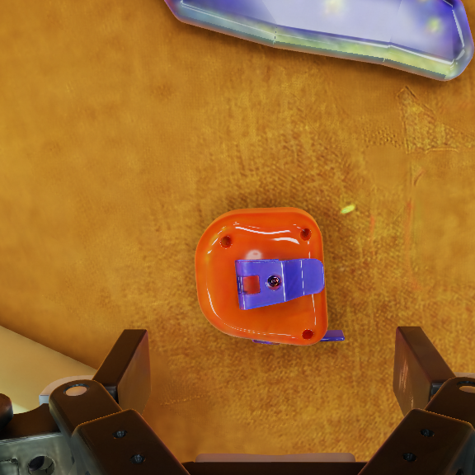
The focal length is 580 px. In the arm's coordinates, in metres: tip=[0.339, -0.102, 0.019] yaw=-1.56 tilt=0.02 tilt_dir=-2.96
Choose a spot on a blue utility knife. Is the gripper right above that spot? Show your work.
Blue utility knife: at (345, 11)
Going straight down, the gripper lands at: (272, 301)
Offset right in the picture: about 0.027 m
Offset up in the picture: about 0.107 m
Picture right, in the arm's axes = (cos(yaw), sin(yaw)) = (cos(-1.56), sin(-1.56)) = (0.011, -1.000)
Picture up, in the arm's axes = (-sin(yaw), cos(yaw)) = (1.000, 0.011)
Move = offset right * picture right + offset up * picture up = 0.027 * (0.011, -1.000) + 0.107 * (1.000, 0.011) = (0.107, -0.026) m
Target = tip + move = (0.339, -0.102) + (0.107, -0.026) = (0.446, -0.128) m
Length of the move = sqrt(0.107^2 + (-0.026)^2) = 0.110 m
Lined up (within 0.02 m)? 0.110 >= 0.02, so no
